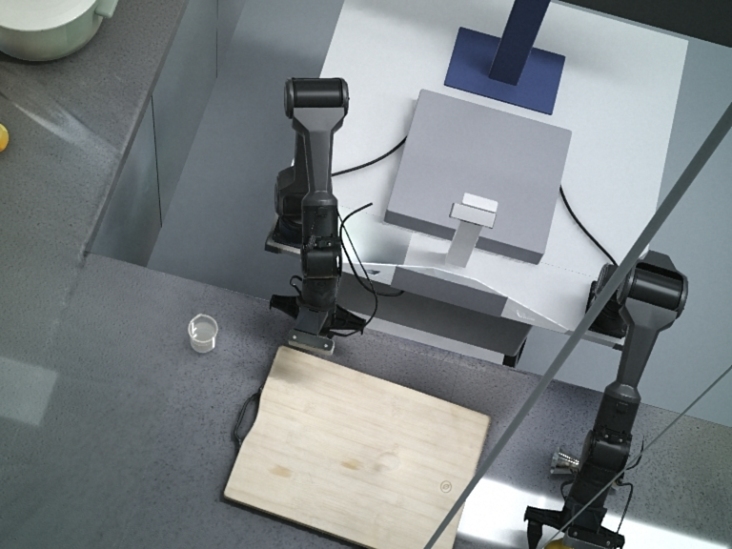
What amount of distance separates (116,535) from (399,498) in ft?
1.49

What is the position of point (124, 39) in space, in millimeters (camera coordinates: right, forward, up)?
(-446, 2525, 434)

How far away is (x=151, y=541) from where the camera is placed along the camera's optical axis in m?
2.17

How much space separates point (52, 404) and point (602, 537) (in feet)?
2.97

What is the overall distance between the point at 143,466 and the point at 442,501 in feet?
1.60

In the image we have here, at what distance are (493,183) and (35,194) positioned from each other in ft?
2.71

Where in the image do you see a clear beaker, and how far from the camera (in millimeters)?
(202, 342), 2243 millimeters

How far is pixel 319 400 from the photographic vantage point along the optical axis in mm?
2267

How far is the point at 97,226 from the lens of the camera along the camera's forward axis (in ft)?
7.85

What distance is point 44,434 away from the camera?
221.7 centimetres

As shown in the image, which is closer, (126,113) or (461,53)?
(126,113)

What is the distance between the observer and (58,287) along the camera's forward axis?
7.610 ft

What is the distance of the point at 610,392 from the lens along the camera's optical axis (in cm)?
207.9

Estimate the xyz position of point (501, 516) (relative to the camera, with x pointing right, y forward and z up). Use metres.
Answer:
(0.223, 2.243, -0.396)

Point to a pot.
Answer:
(79,31)

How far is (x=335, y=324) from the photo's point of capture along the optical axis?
2246 millimetres

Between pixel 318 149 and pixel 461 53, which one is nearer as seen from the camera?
pixel 318 149

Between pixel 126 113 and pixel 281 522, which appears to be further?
pixel 126 113

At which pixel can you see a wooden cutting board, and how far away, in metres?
(294, 455), 2.226 metres

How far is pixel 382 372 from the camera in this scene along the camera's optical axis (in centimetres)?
232.0
